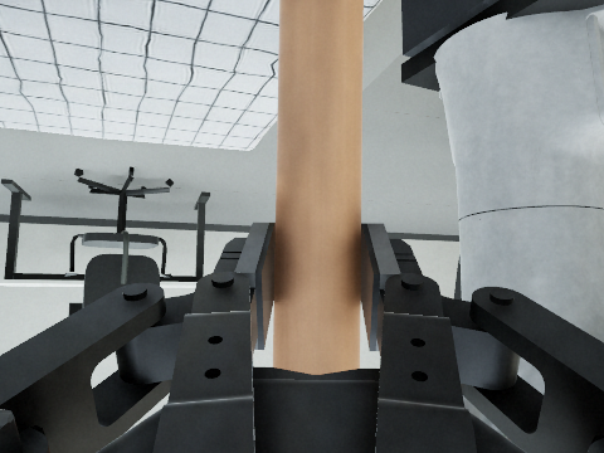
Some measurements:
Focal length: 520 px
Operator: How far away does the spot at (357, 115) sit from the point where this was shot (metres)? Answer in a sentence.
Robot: That's 0.154 m.
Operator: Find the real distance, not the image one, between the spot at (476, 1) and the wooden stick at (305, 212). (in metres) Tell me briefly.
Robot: Somewhere around 0.315 m.
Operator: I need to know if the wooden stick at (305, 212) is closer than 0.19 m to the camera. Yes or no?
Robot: yes
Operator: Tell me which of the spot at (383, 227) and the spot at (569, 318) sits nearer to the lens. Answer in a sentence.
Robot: The spot at (383, 227) is closer.
